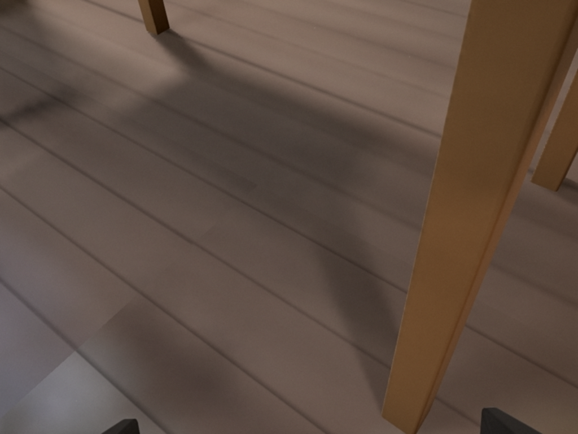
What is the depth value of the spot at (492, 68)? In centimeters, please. About 28.9 centimeters.
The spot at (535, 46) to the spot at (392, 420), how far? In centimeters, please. About 59.6 centimeters.
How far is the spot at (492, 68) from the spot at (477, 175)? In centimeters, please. About 8.1 centimeters.
